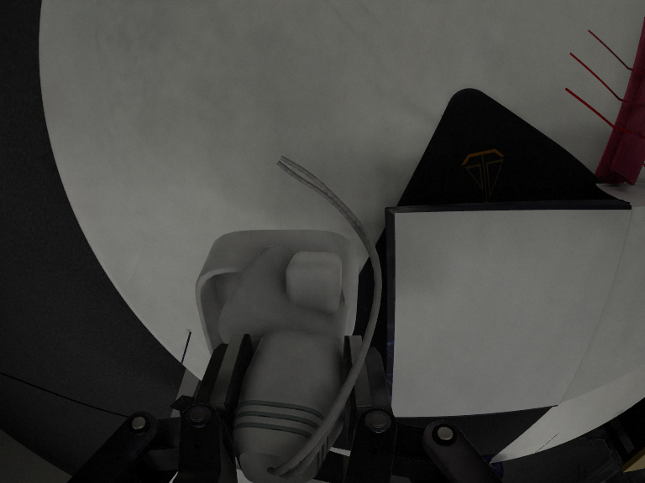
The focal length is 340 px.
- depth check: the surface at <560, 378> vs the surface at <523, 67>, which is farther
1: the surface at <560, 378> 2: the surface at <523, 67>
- 1: the surface at <560, 378>
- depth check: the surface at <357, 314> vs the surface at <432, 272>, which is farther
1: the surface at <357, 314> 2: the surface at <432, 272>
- 1: the surface at <357, 314>
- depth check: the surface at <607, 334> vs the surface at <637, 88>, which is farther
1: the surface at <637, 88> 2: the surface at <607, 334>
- 2: the surface at <607, 334>
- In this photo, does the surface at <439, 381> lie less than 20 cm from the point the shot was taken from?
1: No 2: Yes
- 1: No
